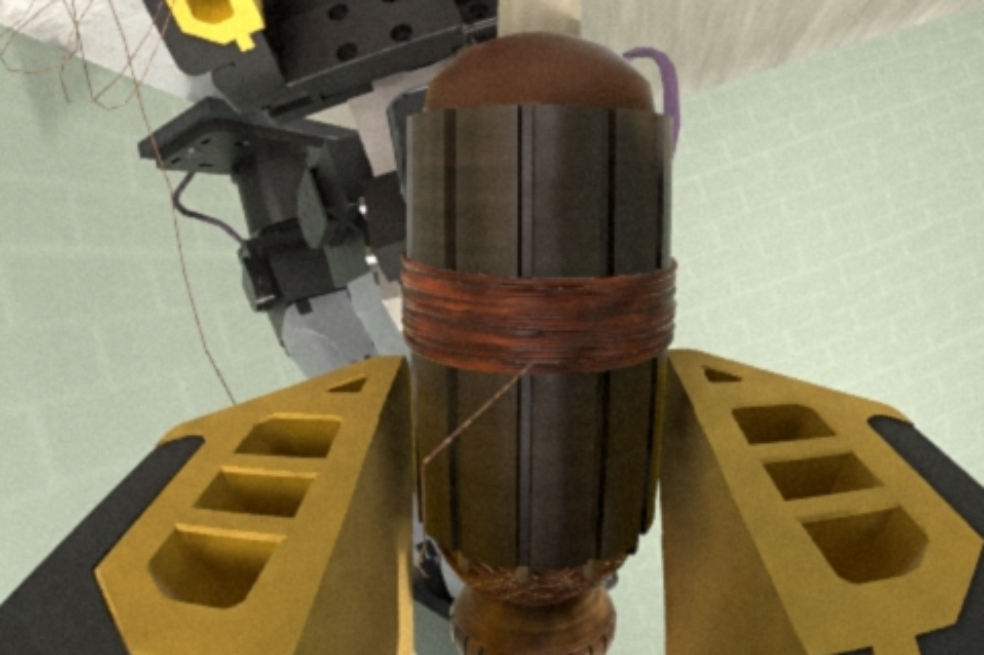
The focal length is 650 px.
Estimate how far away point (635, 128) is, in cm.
6.8
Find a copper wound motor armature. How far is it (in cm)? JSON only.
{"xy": [502, 226], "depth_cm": 6.7}
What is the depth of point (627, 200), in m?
0.068
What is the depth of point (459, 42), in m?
0.178
